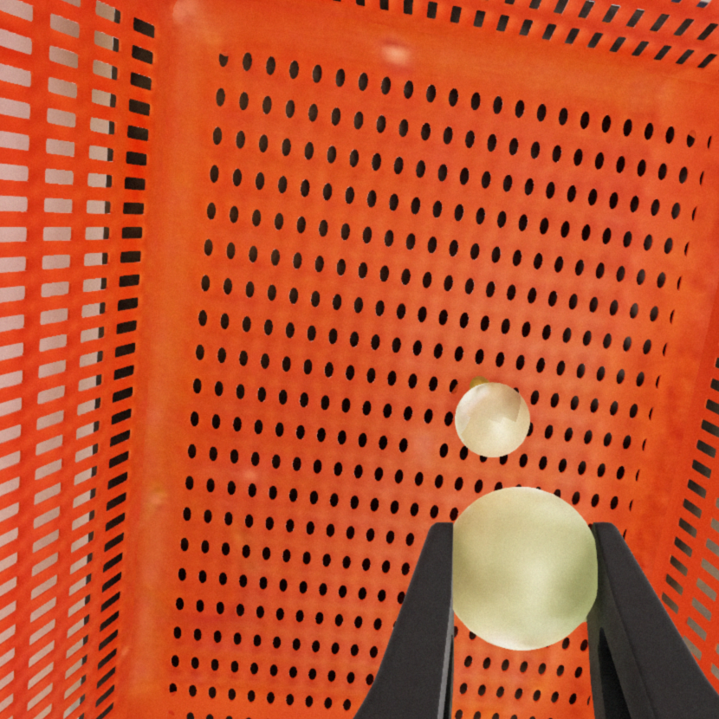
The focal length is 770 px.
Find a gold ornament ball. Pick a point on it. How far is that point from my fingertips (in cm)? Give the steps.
Where the fingertips would meet: at (520, 542), depth ~ 12.3 cm
Gold ornament ball: at (527, 568), depth ~ 10.7 cm
Forward = object depth - fingertip depth = 10.7 - 12.3 = -1.6 cm
Right of the fingertips ~ 0.0 cm
Down from the fingertips ~ 0.0 cm
Distance = sqrt(forward**2 + right**2 + down**2) = sqrt((-1.6)**2 + 0.0**2 + 0.0**2) = 1.6 cm
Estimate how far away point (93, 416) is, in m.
0.225
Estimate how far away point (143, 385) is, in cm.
24.8
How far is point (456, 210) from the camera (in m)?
0.255
